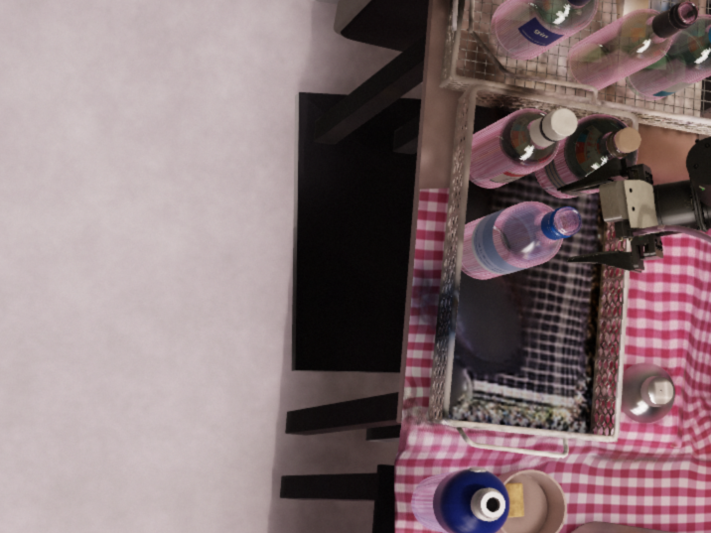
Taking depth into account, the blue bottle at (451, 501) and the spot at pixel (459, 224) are 1.1 feet apart.
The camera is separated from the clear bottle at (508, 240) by 7.6 feet.
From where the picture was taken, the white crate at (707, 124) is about 8.3 feet away.
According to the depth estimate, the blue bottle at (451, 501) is 7.7 feet from the camera.
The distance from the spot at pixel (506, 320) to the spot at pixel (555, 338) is 0.2 feet.
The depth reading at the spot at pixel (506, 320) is 8.3 feet.
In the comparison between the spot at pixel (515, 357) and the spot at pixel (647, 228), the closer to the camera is the spot at pixel (647, 228).
